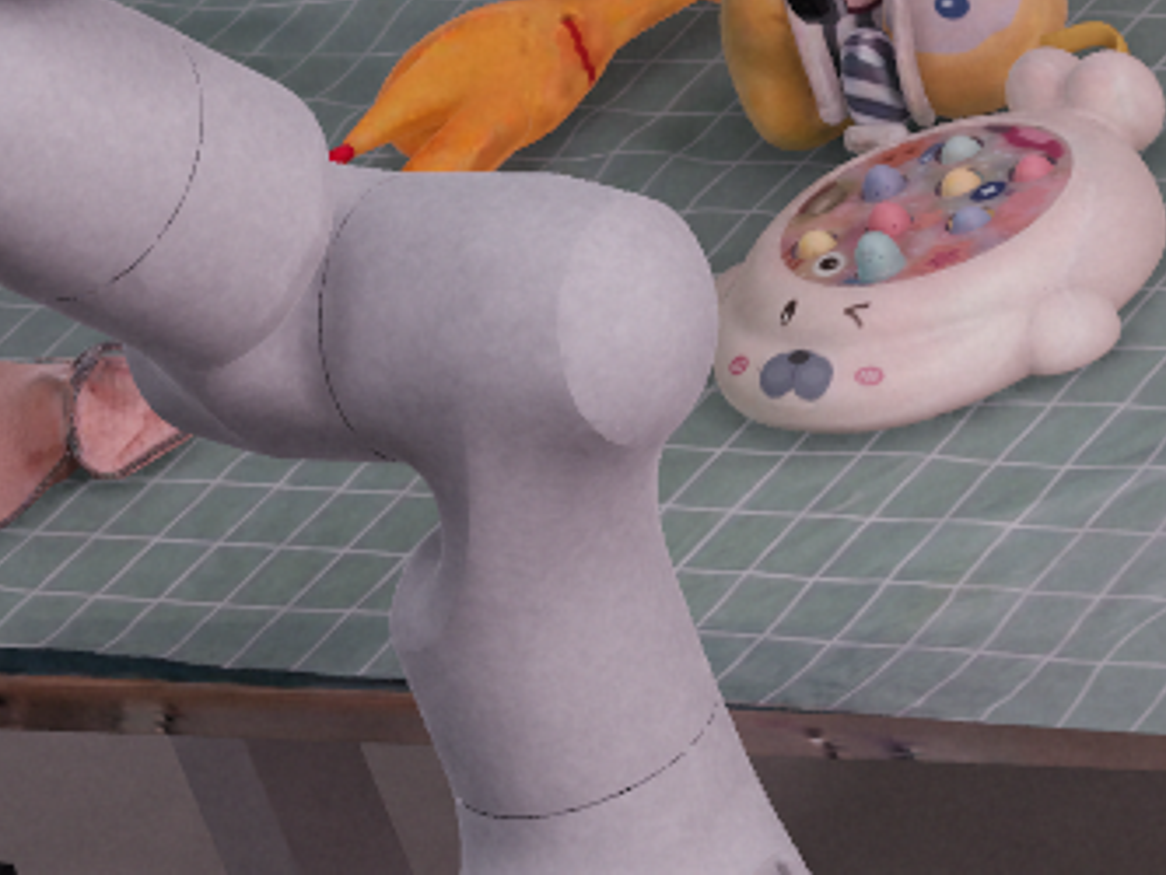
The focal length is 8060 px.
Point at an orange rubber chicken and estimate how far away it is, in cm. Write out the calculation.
Location: (446, 106)
Opposite edges: (500, 0), (574, 110)
Apparent size = sqrt((574 - 500)**2 + (110 - 0)**2) = 133 px
True size ~ 6.5 cm
Depth = focal length * true size / apparent size = 8060 * 6.5 / 133 = 393.9 cm
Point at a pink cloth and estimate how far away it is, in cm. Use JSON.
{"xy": [15, 432], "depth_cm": 382.1}
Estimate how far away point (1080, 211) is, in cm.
361.0
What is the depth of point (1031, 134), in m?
3.686
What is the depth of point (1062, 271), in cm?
358.9
